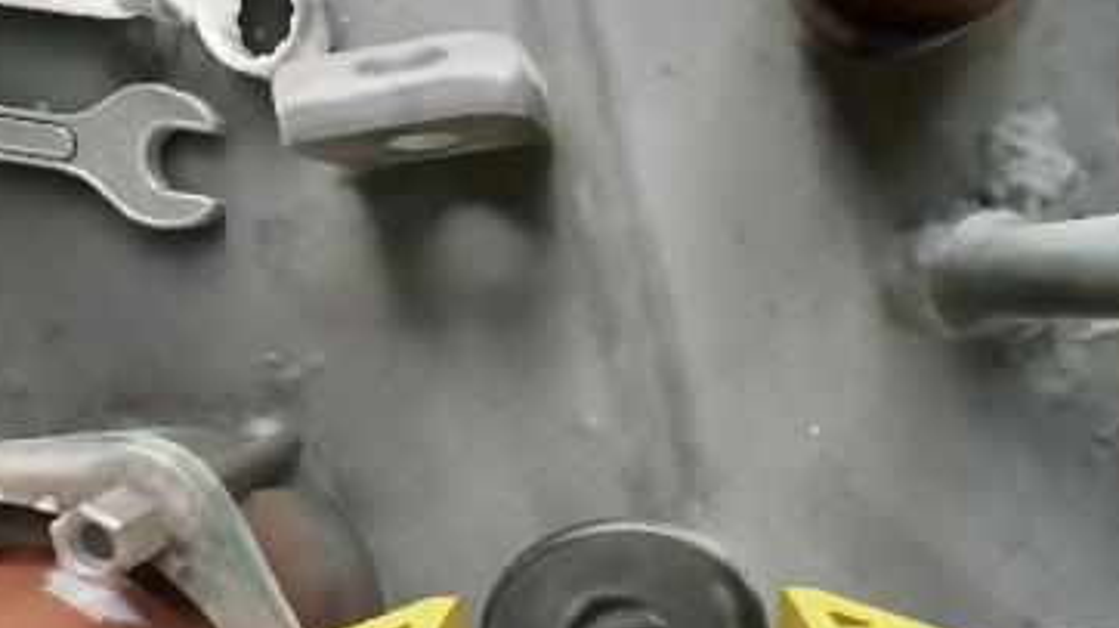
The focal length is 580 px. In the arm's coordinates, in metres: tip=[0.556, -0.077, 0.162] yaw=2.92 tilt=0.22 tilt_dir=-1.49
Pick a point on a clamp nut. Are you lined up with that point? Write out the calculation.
Clamp nut: at (128, 527)
Going straight down, the gripper lands at: (637, 457)
Gap right in the image: about -0.091 m
Gap up in the image: about 0.007 m (measured in the arm's xy plane; from this camera angle, the point appears below the landing spot)
Image right, in the arm's axes = (cos(yaw), sin(yaw)) = (cos(2.92), sin(2.92)) = (-0.976, 0.220)
Image up, in the arm's axes = (-sin(yaw), cos(yaw)) = (-0.220, -0.976)
Move = gap right * image right + gap up * image up = -0.091 * (-0.976, 0.220) + 0.007 * (-0.220, -0.976) = (0.087, -0.027) m
Target = tip + move = (0.556, -0.077) + (0.087, -0.027) = (0.643, -0.104) m
Length of the move = sqrt(0.087^2 + (-0.027)^2) = 0.091 m
Lined up (within 0.02 m)? 0.091 >= 0.02, so no
